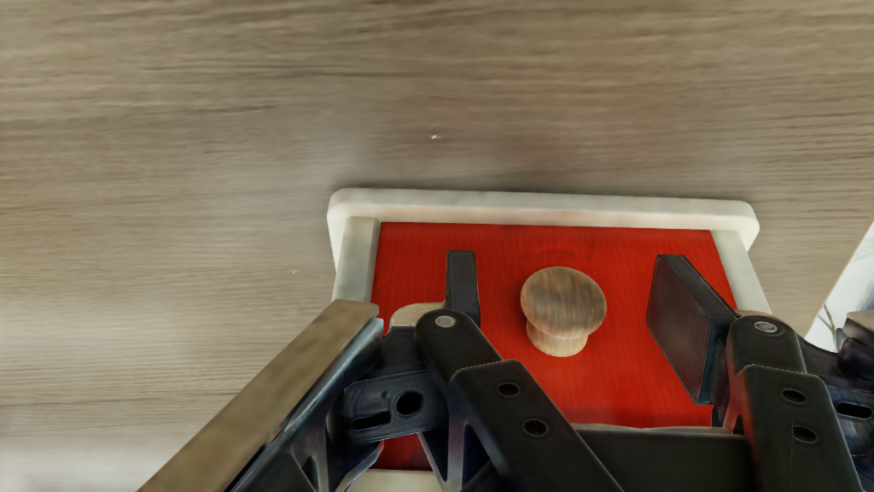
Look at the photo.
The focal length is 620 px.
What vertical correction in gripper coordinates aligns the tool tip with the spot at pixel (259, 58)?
up by 5.4 centimetres
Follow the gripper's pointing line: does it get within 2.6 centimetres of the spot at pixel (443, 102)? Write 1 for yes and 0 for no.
0
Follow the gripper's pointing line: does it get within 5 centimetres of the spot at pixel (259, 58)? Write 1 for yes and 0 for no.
0
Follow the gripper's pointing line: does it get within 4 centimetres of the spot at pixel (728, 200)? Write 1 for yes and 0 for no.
0
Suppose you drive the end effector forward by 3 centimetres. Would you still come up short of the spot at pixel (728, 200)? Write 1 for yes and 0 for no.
1
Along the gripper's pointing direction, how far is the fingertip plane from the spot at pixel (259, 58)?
3.3 centimetres
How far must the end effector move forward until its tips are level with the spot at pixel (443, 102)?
3.8 centimetres
